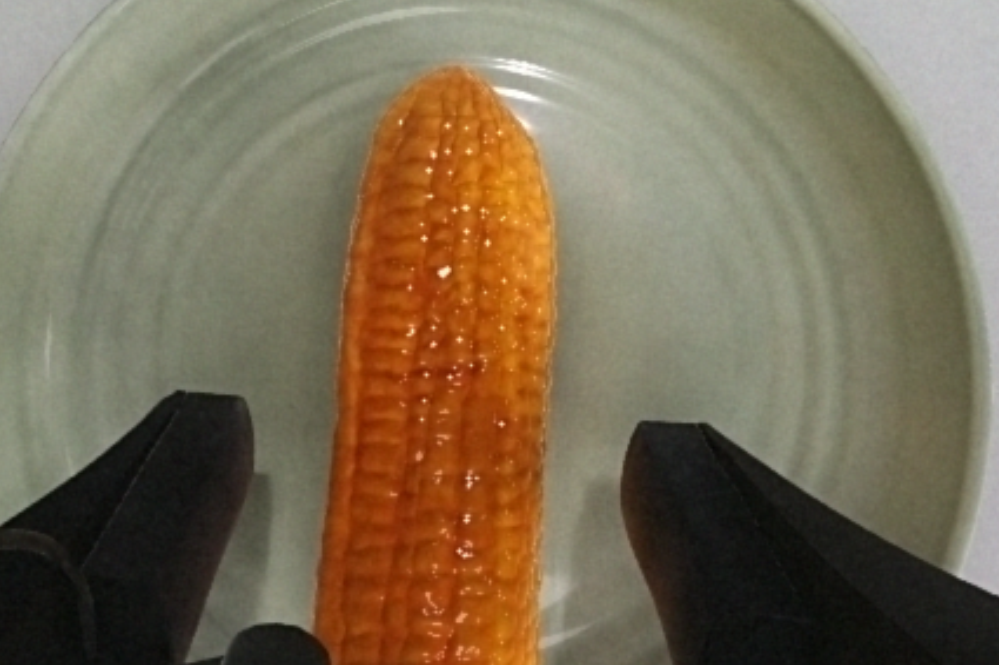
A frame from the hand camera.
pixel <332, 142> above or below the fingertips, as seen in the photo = above
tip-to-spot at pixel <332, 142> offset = left: 2.6 centimetres, up: 4.7 centimetres, forward: 5.3 centimetres
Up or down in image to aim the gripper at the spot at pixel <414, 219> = up
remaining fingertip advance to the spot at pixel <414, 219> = 1.0 centimetres
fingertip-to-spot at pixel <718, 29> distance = 10.6 centimetres
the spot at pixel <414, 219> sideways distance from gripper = left: 0.5 centimetres
